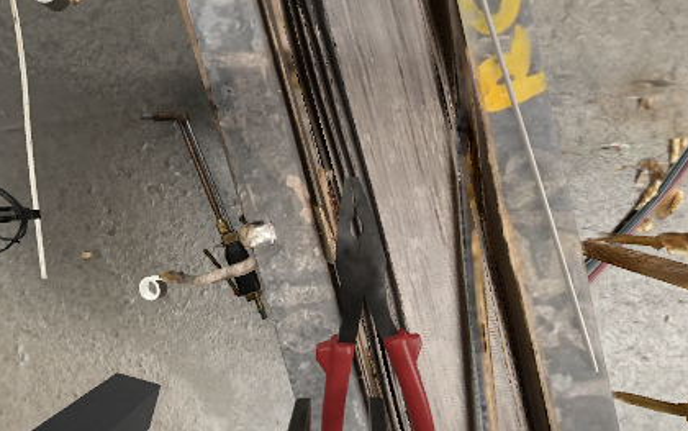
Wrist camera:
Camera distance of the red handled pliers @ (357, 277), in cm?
The depth is 15.4 cm.
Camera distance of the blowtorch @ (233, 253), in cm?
The depth is 70.1 cm.
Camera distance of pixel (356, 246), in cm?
The depth is 15.4 cm.
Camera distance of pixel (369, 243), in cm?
The depth is 15.5 cm.
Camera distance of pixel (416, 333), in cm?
The depth is 16.0 cm.
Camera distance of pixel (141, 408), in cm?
The depth is 68.1 cm.
